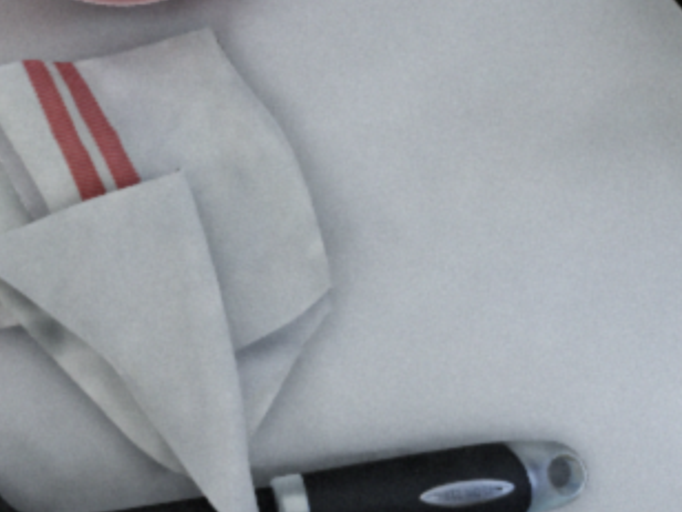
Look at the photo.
- Of the spot at (122, 464) and the white towel near (189, 231), which is a longer way from the camera?
- the spot at (122, 464)
- How far is the spot at (300, 402) located from the white towel near (189, 231)?
- 10.2 centimeters
- What's the camera's distance to the spot at (142, 253)?
- 17.7 centimeters
- Distance between the spot at (122, 464) and the spot at (286, 63) please
- 19.6 centimeters
